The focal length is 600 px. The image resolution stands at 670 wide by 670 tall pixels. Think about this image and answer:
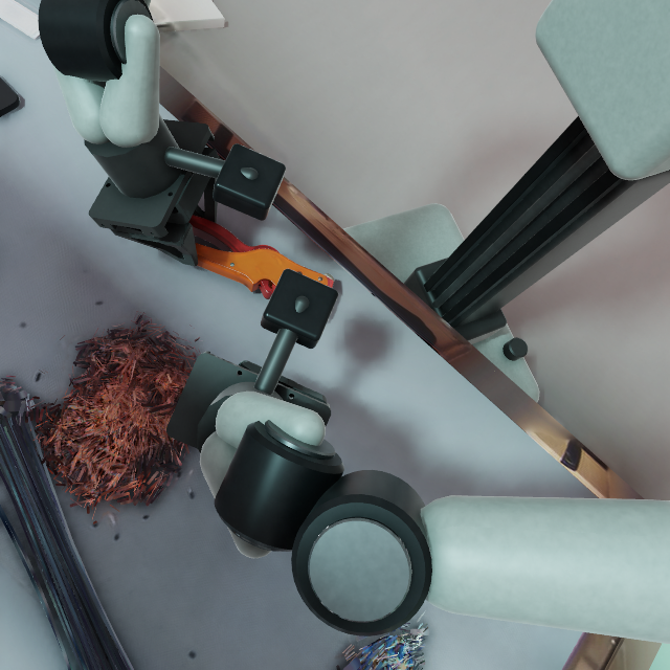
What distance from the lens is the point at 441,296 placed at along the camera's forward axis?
3.376 ft

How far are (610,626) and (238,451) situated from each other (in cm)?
19.0

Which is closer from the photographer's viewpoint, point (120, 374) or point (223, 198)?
point (223, 198)

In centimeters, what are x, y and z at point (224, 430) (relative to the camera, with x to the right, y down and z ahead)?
(-6.5, 5.6, 35.3)

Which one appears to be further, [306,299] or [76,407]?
[76,407]

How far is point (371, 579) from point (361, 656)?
0.27m

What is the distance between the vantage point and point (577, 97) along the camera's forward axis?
495mm

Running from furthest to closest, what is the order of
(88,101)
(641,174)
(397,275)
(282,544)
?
(397,275), (641,174), (88,101), (282,544)

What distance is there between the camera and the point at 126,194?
45.5 cm

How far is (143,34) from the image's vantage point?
0.37 m

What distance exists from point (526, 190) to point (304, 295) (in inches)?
18.25

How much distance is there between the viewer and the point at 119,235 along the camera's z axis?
48.4 centimetres

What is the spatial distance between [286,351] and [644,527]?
23.0 cm

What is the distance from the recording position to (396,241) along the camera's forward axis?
1191mm

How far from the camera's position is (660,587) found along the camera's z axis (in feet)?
0.81

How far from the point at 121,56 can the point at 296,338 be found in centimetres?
20.9

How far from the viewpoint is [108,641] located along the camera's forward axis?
0.44 metres

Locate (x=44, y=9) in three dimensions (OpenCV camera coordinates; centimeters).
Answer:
(-17.9, -20.0, 36.9)

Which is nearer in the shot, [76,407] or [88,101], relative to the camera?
[88,101]

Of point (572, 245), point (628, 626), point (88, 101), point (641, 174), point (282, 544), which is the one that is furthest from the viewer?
point (572, 245)

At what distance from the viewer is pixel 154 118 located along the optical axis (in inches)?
16.11

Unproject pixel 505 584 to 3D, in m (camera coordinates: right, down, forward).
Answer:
(0.073, 0.108, 0.258)

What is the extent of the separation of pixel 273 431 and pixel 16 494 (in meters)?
0.27
